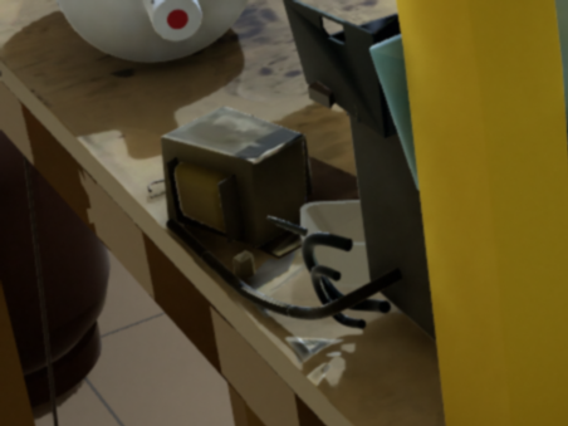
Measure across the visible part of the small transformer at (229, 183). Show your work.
Real size ≈ 6.5 cm
Edge pixels: (211, 233), (255, 117)
Size in pixels = √((255 − 211)² + (233 − 117)²) = 124 px
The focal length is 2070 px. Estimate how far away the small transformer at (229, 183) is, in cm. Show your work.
Distance = focal length × real size / size in pixels = 2070 × 6.5 / 124 = 108.5 cm
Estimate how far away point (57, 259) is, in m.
2.20
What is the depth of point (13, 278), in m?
2.17
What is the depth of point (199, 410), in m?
2.24
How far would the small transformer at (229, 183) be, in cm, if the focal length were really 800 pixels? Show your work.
Distance = focal length × real size / size in pixels = 800 × 6.5 / 124 = 41.9 cm
